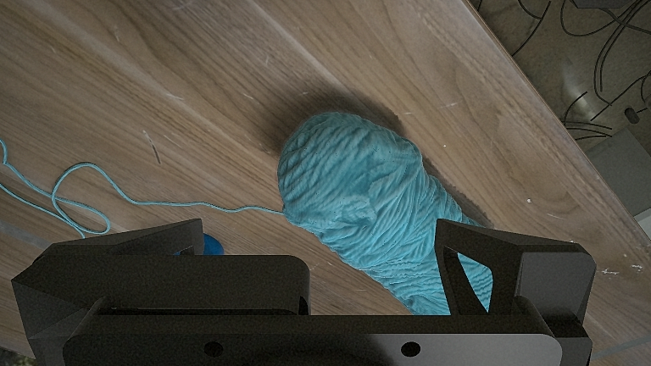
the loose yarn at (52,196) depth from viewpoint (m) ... 0.448
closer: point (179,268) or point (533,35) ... point (179,268)
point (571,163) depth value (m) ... 0.433
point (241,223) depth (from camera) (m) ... 0.485
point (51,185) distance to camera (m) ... 0.448
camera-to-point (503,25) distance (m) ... 1.243
